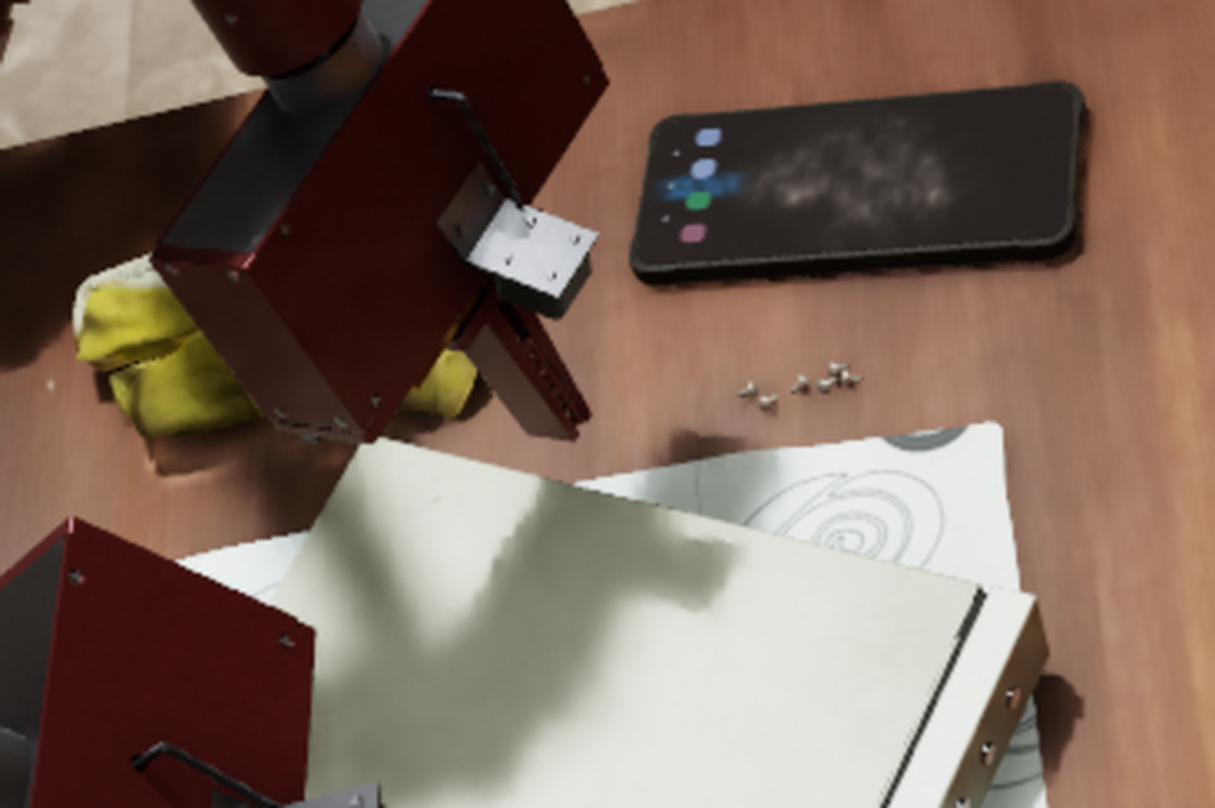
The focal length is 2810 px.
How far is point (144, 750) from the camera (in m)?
0.739
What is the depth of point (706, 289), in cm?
109.6
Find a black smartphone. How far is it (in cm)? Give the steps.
Pixel: (703, 170)
Endpoints: (639, 196), (1078, 168)
Size in pixels = √((1078 − 639)² + (196 − 168)²) = 440 px
True size ≈ 17.0 cm
Depth = focal length × true size ÷ size in pixels = 2810 × 17.0 ÷ 440 = 108.6 cm
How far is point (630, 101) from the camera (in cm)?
116.8
